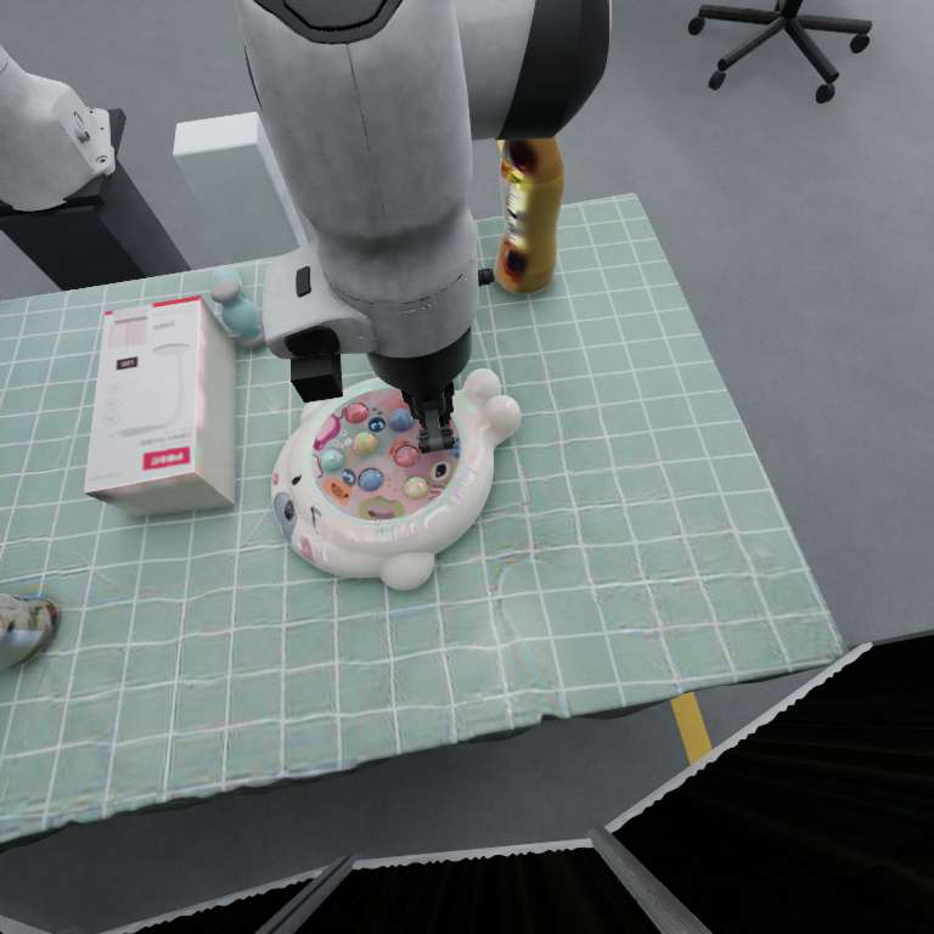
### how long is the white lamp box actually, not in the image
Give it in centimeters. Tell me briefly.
Roughly 21.7 centimeters.

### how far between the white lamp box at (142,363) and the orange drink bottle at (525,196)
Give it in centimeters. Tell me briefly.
Somewhere around 40.6 centimeters.

